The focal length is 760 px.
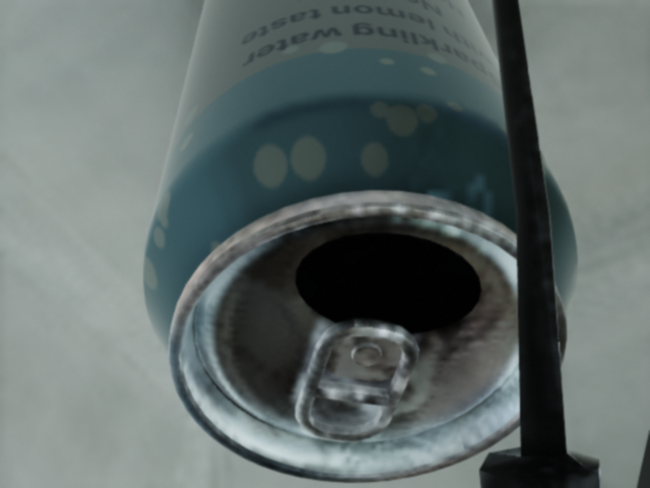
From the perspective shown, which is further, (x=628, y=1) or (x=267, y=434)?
(x=628, y=1)

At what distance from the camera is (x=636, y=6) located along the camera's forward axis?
20.2 centimetres

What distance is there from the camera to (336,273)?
0.324 ft

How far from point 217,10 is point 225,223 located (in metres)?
0.067

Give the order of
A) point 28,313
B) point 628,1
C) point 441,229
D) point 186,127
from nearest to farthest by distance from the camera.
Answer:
point 441,229, point 186,127, point 628,1, point 28,313

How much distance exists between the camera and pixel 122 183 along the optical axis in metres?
0.231

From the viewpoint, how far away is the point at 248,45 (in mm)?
119

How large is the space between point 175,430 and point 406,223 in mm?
198

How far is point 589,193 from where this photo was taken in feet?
0.780

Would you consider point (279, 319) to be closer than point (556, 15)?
Yes

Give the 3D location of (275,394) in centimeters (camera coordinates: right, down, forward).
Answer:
(-0.7, 2.3, 11.4)

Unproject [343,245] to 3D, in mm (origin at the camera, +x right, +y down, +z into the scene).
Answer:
(2, 0, 96)

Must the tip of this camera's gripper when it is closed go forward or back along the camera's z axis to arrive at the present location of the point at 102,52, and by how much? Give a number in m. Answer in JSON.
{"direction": "forward", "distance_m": 0.099}

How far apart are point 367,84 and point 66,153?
149 mm

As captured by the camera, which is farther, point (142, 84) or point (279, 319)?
point (142, 84)

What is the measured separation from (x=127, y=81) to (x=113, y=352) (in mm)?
94

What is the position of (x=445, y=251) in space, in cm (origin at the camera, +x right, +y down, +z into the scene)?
(1.5, 0.1, 9.7)

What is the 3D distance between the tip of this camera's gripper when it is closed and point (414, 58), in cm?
4.8

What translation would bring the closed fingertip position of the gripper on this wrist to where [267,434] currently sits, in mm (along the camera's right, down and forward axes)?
(-7, 11, 15)

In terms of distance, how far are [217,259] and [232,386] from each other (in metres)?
0.028

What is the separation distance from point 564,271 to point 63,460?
167 mm

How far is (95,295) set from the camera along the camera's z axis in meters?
0.250

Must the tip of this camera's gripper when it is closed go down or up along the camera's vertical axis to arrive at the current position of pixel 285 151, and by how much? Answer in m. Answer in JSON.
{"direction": "up", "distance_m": 0.030}

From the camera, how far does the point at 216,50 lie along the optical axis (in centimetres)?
12.8

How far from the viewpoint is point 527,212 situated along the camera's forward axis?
0.112 feet

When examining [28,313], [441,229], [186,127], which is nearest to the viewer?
[441,229]

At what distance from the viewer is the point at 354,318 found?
0.103 meters
